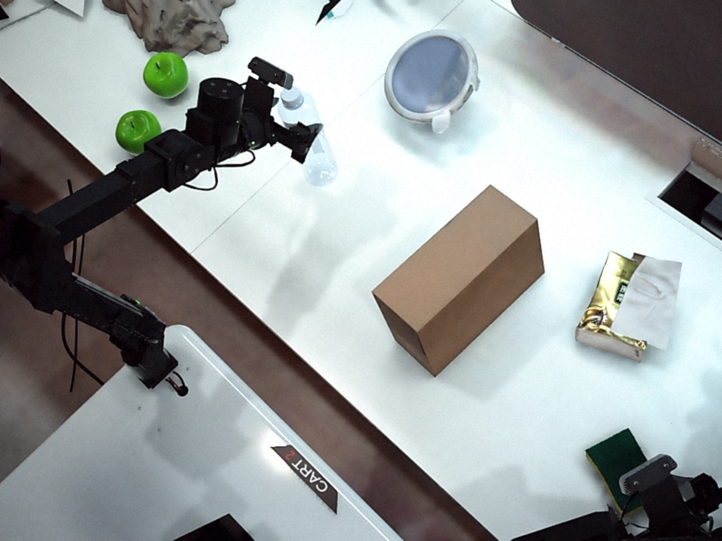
What's the spatial distance between point [98, 237] and the brown box at [441, 317]? No need to be exact. Reply in plain English. Answer: They're about 1.5 meters apart.
Tell me the distance from the viewpoint to the green apple at [161, 78]. No need to be exact. Reply in plain English. Answer: 1.8 meters.
Please tell me the depth of the round food container at [439, 77] as seen from the camera. No need to be exact. Reply in plain English. Answer: Looks like 1.6 meters.
